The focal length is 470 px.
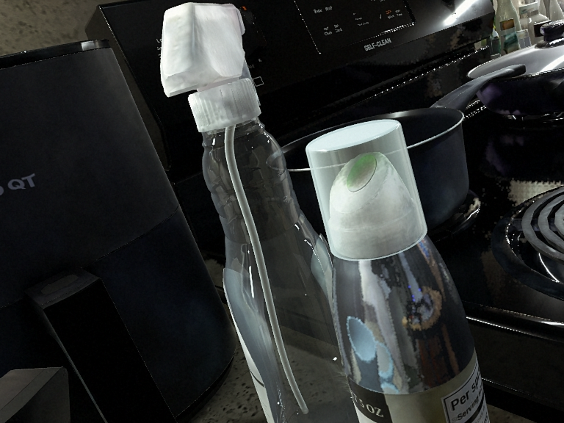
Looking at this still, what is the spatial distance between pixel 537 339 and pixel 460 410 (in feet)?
0.382

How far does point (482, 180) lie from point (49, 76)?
0.443 m

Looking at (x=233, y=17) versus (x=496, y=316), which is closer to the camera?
(x=233, y=17)

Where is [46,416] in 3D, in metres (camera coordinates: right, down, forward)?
(-0.031, 0.027, 0.063)

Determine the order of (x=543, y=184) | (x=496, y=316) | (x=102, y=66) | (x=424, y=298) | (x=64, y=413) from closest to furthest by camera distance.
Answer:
(x=64, y=413) < (x=424, y=298) < (x=496, y=316) < (x=102, y=66) < (x=543, y=184)

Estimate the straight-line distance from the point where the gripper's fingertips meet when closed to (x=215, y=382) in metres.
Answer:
0.336

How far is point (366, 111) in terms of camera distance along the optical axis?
720mm

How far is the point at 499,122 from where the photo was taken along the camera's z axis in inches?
28.96

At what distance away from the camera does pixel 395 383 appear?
0.164 meters

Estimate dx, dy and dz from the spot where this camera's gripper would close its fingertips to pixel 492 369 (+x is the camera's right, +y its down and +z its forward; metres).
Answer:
(0.123, 0.066, 0.209)

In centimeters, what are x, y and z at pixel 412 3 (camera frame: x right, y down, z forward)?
(21.5, -34.4, 77.0)

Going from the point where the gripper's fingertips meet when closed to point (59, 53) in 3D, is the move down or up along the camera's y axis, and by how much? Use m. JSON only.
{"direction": "up", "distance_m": 0.132}

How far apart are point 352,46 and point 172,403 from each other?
0.527m

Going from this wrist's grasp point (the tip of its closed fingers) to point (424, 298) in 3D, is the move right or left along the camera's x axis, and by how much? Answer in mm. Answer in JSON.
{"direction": "right", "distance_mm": 41}

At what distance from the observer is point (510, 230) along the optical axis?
0.398 metres

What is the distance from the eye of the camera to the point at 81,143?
309 millimetres

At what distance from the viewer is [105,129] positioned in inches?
12.73

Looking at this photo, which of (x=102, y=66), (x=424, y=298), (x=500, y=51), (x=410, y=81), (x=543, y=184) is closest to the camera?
(x=424, y=298)

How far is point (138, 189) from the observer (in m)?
0.341

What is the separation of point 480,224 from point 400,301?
307 millimetres

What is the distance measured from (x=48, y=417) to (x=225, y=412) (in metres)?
0.333

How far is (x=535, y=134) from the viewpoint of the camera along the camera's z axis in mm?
631

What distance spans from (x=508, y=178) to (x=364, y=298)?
0.423 m

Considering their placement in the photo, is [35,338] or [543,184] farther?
[543,184]

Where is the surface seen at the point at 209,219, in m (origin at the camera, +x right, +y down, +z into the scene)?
(-0.085, 0.009, 0.557)

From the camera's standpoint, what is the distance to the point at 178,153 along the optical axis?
1.680 ft
